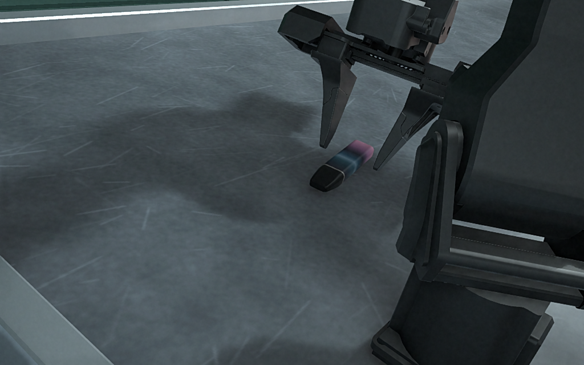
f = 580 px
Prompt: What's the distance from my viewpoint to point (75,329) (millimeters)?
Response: Approximately 249 mm.

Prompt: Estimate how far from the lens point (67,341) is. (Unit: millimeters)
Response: Approximately 242 mm.

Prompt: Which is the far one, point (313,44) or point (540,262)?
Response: Point (313,44).

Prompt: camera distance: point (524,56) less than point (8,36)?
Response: Yep.

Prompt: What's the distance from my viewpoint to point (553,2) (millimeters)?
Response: Approximately 242 mm.

